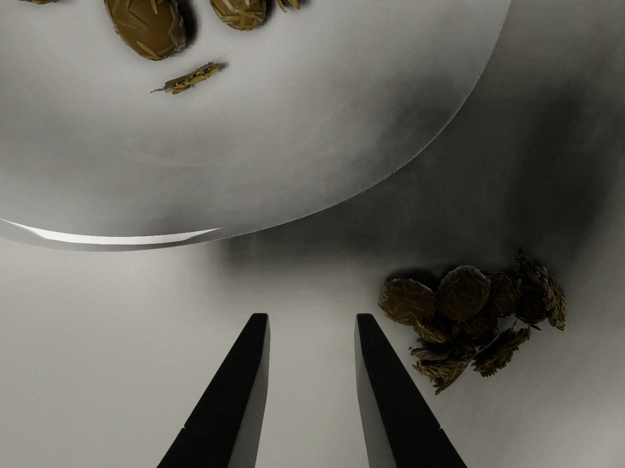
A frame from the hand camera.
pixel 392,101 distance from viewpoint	0.132 m
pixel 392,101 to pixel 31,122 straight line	0.122 m
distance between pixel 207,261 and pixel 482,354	0.138 m
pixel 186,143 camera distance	0.147 m
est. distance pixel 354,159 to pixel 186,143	0.061 m
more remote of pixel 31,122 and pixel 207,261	pixel 207,261
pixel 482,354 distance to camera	0.195 m
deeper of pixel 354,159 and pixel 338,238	pixel 338,238
